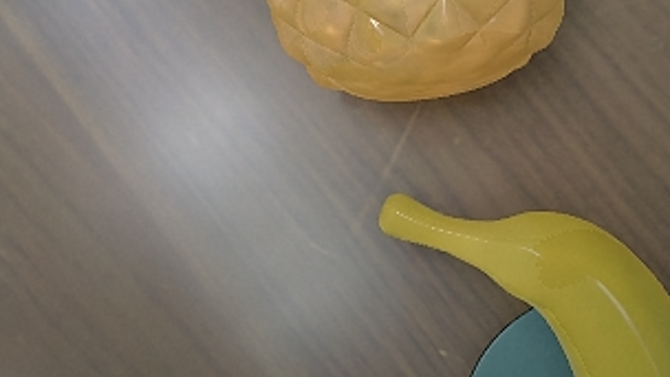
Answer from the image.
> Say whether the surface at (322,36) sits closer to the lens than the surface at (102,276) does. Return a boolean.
True
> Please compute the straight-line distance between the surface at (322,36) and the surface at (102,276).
Around 11.9 centimetres
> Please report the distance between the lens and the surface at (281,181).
Around 24.4 centimetres
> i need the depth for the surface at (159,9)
Around 24.5 centimetres
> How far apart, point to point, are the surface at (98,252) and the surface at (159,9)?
Around 8.1 centimetres
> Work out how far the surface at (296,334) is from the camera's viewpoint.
Around 24.3 centimetres
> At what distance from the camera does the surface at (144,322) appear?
Around 24.5 centimetres
